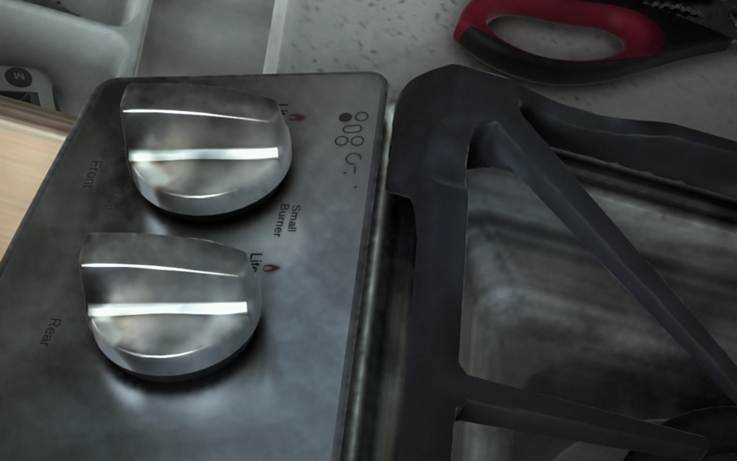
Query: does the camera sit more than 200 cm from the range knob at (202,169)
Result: Nope
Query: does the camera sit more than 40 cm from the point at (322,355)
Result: Yep
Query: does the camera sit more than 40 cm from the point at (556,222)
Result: Yep
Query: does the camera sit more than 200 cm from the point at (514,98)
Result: Nope
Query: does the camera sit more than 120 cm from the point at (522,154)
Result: Nope
